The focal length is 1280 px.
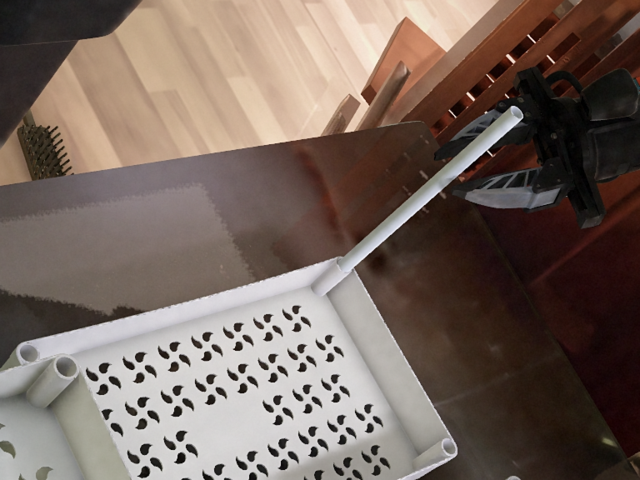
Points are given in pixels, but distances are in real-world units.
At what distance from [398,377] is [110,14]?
405 mm

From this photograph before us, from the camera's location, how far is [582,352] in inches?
58.07

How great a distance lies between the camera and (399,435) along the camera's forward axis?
3.687ft

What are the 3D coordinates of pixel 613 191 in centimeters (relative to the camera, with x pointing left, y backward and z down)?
(-30.7, -133.8, -5.1)

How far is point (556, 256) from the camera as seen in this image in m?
1.41

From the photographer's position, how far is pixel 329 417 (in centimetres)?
108.8

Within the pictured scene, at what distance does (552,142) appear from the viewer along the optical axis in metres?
1.05

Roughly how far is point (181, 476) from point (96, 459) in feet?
0.63

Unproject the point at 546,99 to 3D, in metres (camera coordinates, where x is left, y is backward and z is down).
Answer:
(-0.188, -1.064, -0.117)

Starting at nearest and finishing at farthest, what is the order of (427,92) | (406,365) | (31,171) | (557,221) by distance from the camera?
(406,365) → (557,221) → (427,92) → (31,171)

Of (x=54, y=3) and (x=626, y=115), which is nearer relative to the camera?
(x=54, y=3)

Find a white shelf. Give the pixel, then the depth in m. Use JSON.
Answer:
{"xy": [243, 429], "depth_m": 1.028}

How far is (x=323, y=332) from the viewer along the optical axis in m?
1.14

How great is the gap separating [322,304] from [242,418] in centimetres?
16.3

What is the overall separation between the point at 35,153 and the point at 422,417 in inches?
43.86

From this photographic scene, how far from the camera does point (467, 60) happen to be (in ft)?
4.57

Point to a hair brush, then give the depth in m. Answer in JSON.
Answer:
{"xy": [39, 137], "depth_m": 2.053}

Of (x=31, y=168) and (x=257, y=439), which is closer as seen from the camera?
(x=257, y=439)

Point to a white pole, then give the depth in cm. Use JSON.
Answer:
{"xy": [512, 117], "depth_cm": 98.0}

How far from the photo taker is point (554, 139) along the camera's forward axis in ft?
3.40
